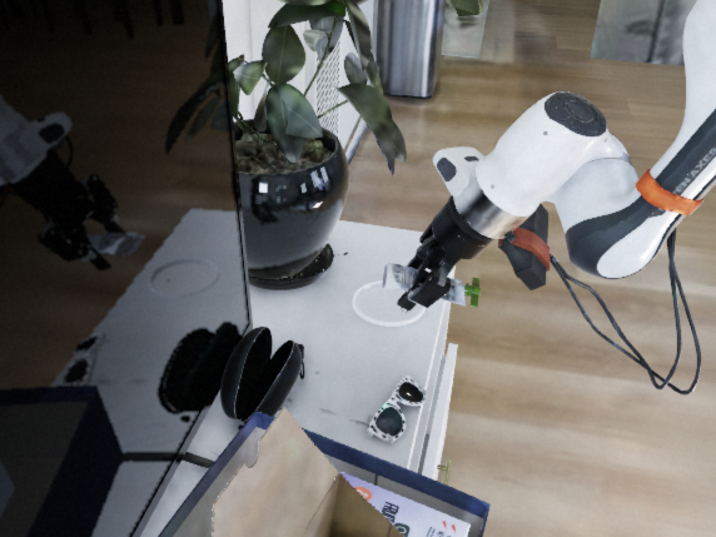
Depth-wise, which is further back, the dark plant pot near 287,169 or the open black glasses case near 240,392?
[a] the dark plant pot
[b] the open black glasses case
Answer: [a] the dark plant pot
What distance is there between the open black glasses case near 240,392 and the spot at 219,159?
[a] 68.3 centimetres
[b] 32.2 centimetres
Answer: [b] 32.2 centimetres
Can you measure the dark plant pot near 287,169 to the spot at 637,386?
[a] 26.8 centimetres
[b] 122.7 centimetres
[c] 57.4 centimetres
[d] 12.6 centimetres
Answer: [b] 122.7 centimetres
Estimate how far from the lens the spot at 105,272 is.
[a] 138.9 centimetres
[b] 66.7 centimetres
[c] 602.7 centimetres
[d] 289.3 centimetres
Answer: [b] 66.7 centimetres
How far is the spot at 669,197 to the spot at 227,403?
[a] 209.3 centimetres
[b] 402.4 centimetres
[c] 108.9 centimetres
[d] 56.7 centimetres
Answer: [d] 56.7 centimetres
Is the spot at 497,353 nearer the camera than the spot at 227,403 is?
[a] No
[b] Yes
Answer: [a] No
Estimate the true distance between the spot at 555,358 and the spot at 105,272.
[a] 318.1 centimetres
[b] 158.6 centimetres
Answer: [b] 158.6 centimetres
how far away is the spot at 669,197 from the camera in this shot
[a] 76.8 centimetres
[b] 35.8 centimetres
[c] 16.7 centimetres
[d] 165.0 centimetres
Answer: [a] 76.8 centimetres
